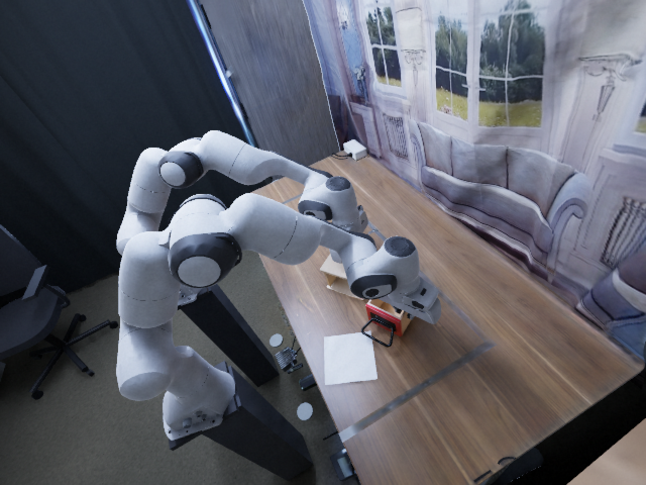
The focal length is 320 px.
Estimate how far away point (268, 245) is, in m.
0.599
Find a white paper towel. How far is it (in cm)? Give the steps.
Position in the image: (341, 367)
Opposite edges: (325, 360), (374, 355)
Size in the image = √((374 − 325)² + (360 − 355)²) = 49 px
True size ≈ 15.0 cm
Distance from the camera = focal length × true size ÷ size in the image = 320 × 15.0 ÷ 49 = 98.0 cm
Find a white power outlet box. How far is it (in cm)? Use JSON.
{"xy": [359, 151], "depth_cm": 167.0}
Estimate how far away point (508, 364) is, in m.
0.854
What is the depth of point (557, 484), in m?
1.304
